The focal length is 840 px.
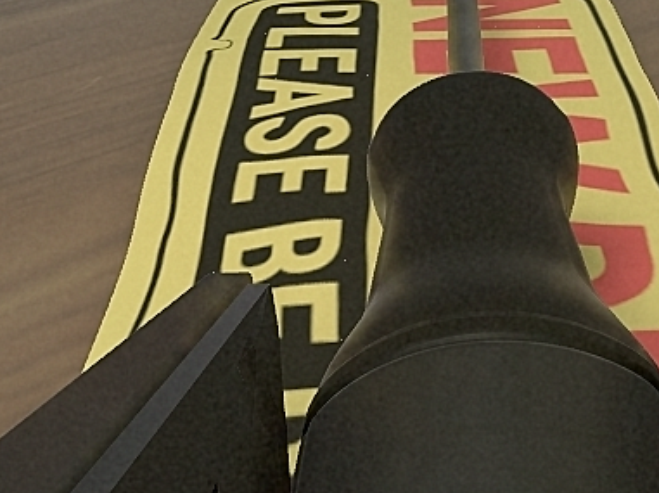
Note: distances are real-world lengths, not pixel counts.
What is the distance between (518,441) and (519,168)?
4.7 cm

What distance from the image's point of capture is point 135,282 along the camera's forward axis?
0.14 metres

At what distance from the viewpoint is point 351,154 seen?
16.4cm

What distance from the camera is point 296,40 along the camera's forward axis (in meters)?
0.21

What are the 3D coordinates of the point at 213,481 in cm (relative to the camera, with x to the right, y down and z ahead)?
(-0.8, 1.6, 5.7)

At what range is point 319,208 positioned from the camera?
0.15 meters

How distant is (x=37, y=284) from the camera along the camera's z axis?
15.2 centimetres

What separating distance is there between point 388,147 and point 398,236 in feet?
0.07

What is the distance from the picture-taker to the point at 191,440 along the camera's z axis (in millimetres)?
52

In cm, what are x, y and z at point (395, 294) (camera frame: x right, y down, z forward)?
(0.6, 0.4, 7.4)

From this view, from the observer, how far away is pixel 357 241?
142 millimetres

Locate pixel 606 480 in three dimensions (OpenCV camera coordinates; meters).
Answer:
(0.017, 0.015, 0.051)

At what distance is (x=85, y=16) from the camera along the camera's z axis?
24.3 cm

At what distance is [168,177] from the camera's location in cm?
16.6
